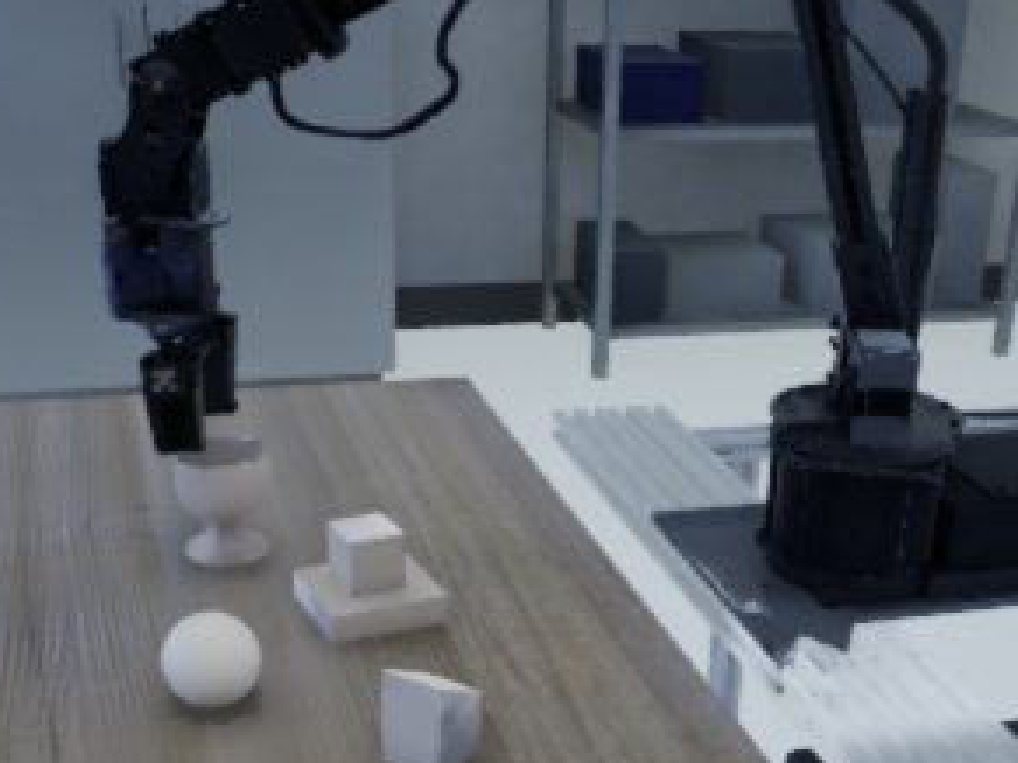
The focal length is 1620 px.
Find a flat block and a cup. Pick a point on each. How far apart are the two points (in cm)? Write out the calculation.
Flat block: at (334, 617), depth ≈ 77.2 cm
Cup: at (229, 481), depth ≈ 82.8 cm
Offset in the image plane ≈ 9.4 cm
Depth offset = 82.8 − 77.2 = 5.6 cm
Distance = √(offset in the image plane² + depth offset²) = √(9.4² + 5.6²) = 10.9 cm
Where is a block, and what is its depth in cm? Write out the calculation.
Position in the image: (414, 715)
Opposite edges: (381, 724), (478, 724)
Apparent size = 478 − 381 = 97 px
True size ≈ 4.0 cm
Depth = focal length × true size / apparent size = 1620 × 4.0 / 97 = 66.8 cm
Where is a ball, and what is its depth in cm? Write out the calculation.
Position in the image: (204, 659)
Opposite edges: (178, 693), (244, 626)
Apparent size = √((244 − 178)² + (693 − 626)²) = 94 px
True size ≈ 4.0 cm
Depth = focal length × true size / apparent size = 1620 × 4.0 / 94 = 68.9 cm
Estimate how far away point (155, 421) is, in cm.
77.9
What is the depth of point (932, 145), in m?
1.04
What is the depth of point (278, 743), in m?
0.69
